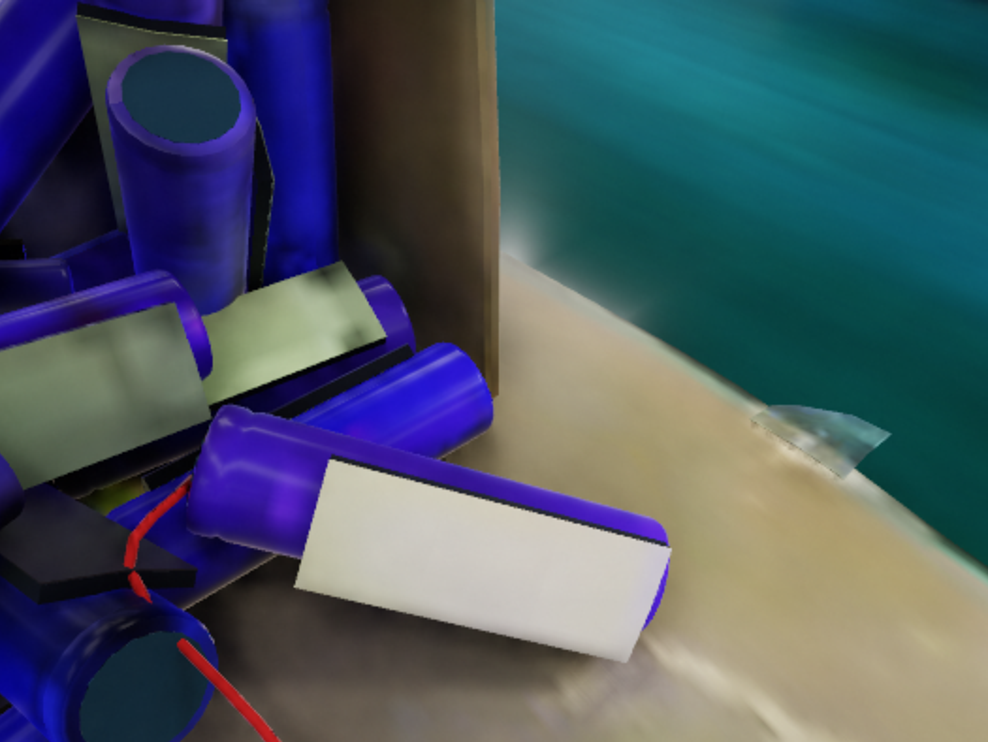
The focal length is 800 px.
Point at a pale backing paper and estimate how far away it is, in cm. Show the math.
Location: (352, 522)
Endpoints: (312, 523), (648, 611)
Size in the image = sqrt((648 - 312)**2 + (611 - 523)**2) = 347 px
True size ~ 4.8 cm
Depth = focal length * true size / size in the image = 800 * 4.8 / 347 = 11.1 cm
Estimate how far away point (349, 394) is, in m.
0.135
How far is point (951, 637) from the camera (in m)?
0.128
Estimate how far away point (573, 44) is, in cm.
30.4
